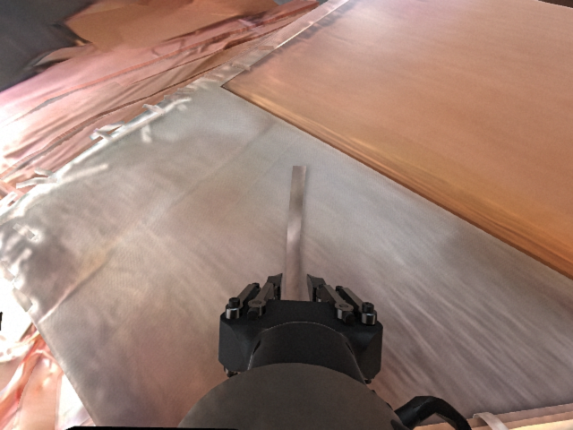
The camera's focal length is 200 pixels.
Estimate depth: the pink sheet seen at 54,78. The depth of the pink sheet seen at 54,78 is 40.3 in.
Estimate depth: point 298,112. The depth of point 298,112 is 13.8 in.
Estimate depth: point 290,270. The depth of point 290,270 is 9.7 in.
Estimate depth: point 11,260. The depth of point 11,260 is 10.4 in.
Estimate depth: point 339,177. The depth of point 339,177 is 11.6 in.
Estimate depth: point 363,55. The depth of point 363,55 is 16.9 in.
